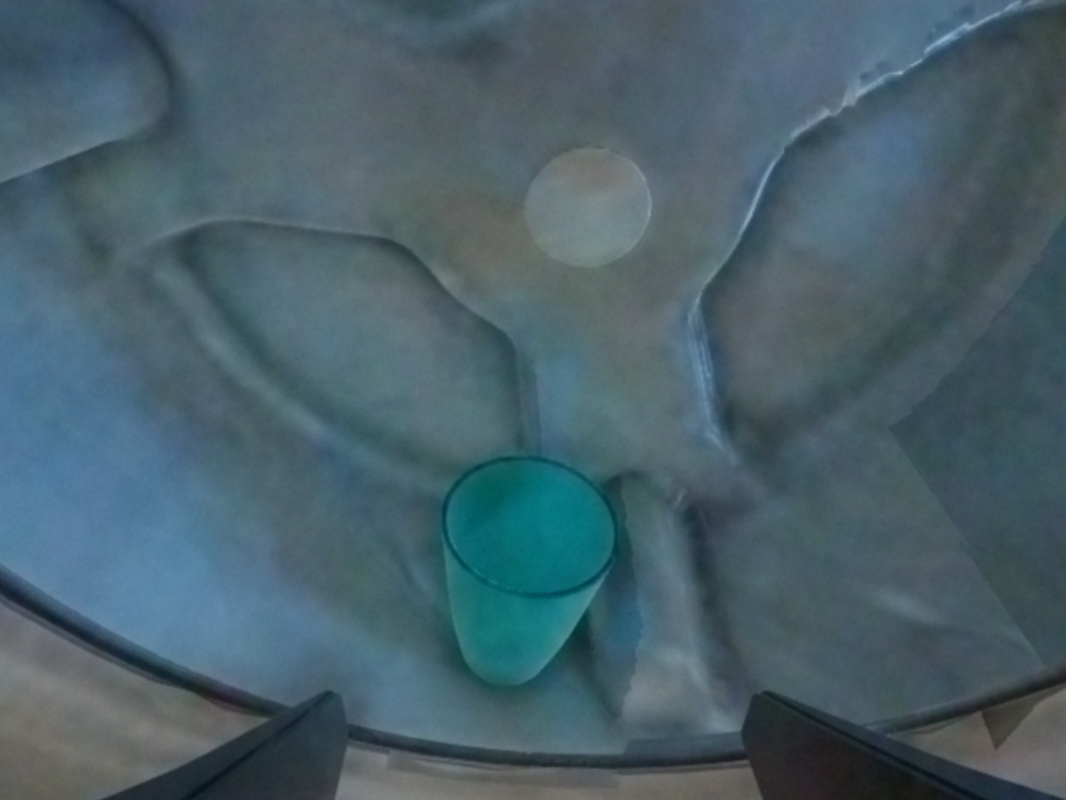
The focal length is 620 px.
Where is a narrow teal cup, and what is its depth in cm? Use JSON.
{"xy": [505, 558], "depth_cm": 17.1}
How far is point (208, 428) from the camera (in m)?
0.17
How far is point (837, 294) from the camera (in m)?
0.16
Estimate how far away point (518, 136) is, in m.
0.13
